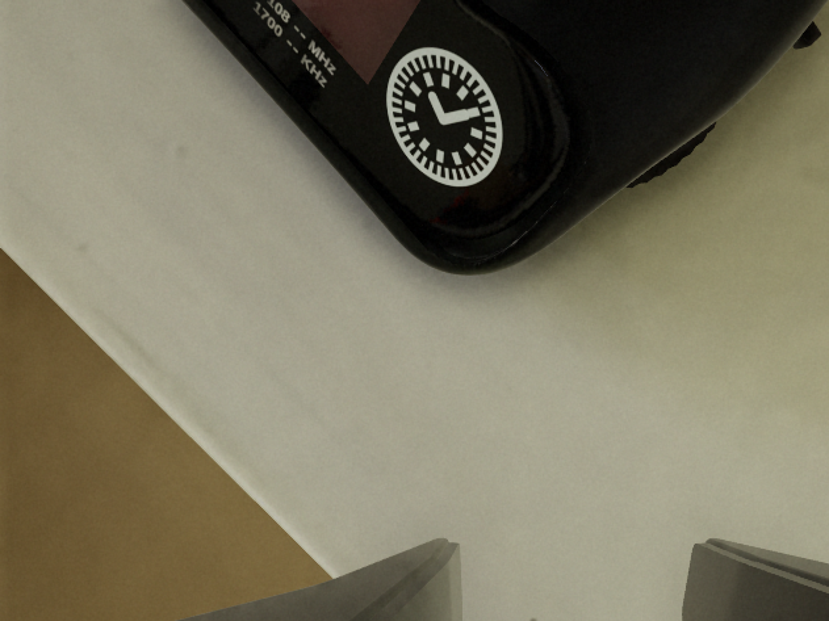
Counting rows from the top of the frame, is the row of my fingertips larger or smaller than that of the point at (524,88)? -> larger
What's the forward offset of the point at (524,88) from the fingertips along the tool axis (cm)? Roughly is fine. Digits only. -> 5
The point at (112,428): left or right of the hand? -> left
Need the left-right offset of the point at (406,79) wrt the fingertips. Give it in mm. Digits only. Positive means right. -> -20
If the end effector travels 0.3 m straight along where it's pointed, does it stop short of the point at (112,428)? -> nope
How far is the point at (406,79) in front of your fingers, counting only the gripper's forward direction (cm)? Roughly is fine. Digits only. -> 6
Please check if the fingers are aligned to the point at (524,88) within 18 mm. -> nope
